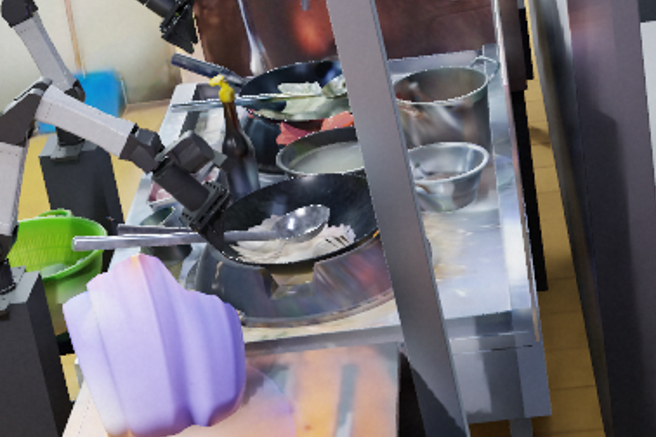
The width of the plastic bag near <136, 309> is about 0.27 m.
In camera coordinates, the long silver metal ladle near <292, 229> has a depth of 3.58 m.
